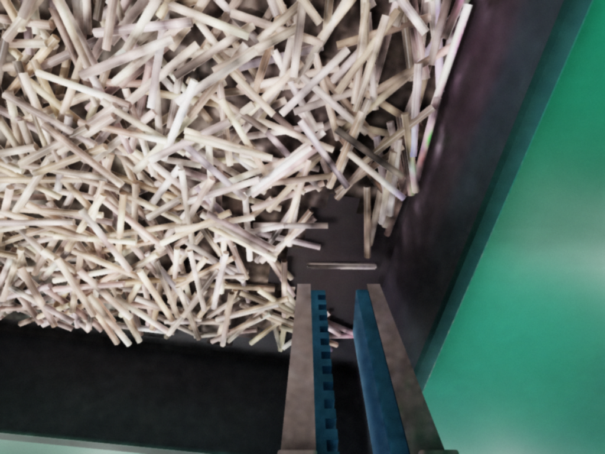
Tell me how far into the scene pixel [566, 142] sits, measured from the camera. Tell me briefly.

12.1 centimetres.

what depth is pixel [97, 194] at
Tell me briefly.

11.6 centimetres from the camera.

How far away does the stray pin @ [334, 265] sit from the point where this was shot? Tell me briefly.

About 13.6 centimetres.

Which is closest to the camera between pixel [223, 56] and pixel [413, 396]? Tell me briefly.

Closer: pixel [413, 396]

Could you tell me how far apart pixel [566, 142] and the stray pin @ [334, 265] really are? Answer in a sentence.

The distance is about 8.4 centimetres.

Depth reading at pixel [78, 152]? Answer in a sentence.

Its depth is about 10.6 centimetres.

